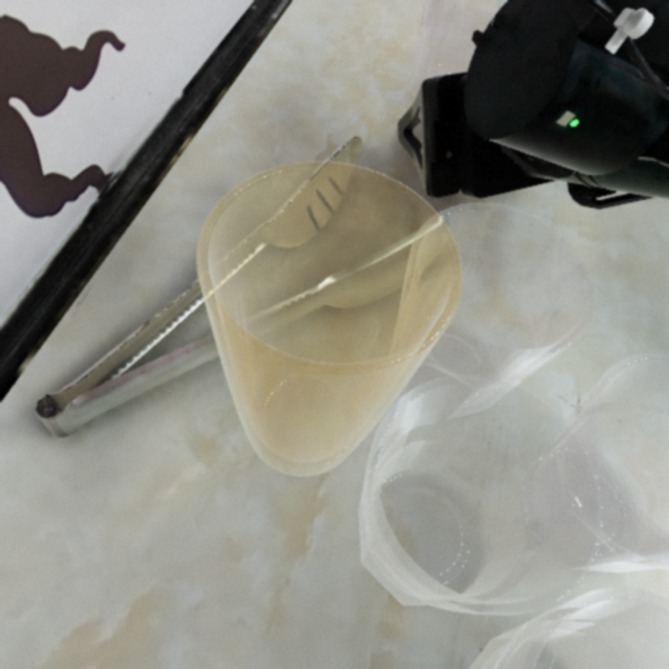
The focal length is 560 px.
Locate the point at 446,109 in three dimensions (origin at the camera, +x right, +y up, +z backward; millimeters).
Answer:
(62, 126, -312)

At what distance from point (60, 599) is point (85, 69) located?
299 millimetres

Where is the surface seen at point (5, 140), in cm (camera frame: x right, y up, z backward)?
(-17.7, 10.5, -30.1)

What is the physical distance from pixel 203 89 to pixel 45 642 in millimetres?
401

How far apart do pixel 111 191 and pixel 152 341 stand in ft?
0.466

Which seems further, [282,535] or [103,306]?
[103,306]

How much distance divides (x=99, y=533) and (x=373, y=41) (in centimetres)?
43.7

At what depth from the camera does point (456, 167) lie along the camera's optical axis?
34.0 centimetres

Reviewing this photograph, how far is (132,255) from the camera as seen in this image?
0.337 meters

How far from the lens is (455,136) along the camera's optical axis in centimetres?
32.0

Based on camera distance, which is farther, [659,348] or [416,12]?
[416,12]

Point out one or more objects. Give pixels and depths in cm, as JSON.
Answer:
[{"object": "clear glass", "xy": [451, 454], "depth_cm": 26.0}, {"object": "yellow glass", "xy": [319, 359], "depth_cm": 29.1}]

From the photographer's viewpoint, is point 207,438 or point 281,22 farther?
point 281,22

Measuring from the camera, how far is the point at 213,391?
0.298 metres

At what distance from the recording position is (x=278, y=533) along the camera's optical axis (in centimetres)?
26.4

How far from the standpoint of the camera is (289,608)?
0.815ft

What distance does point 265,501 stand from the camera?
271 millimetres

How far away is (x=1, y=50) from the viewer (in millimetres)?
286
